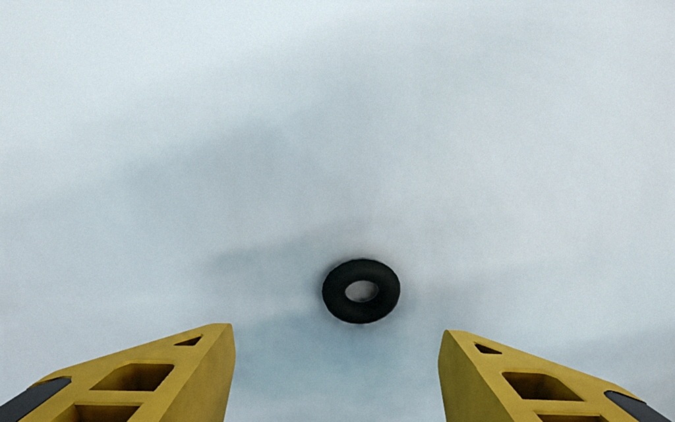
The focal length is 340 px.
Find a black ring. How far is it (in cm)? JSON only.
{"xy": [390, 291], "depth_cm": 10.6}
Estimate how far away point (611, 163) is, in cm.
9.4
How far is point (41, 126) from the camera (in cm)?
9.1
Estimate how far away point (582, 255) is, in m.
0.108
